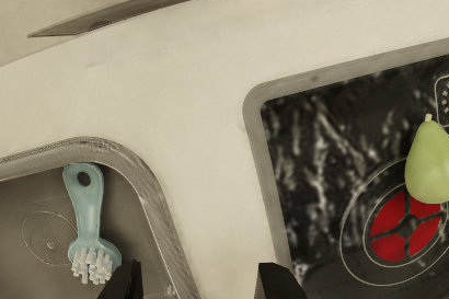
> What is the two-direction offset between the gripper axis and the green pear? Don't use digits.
Right by eleven centimetres, then up by five centimetres
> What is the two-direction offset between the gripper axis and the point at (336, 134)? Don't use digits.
Right by seven centimetres, then up by five centimetres
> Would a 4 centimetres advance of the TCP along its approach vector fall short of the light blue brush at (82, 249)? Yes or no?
Yes
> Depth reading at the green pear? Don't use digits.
Fourteen centimetres
